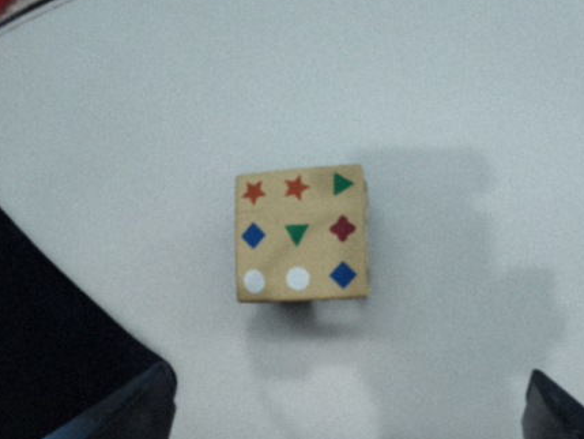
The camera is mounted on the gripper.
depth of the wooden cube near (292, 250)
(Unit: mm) 160 millimetres
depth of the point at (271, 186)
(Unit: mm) 167 millimetres
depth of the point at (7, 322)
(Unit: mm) 268 millimetres
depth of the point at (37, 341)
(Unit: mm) 255 millimetres
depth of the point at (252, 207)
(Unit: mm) 167 millimetres
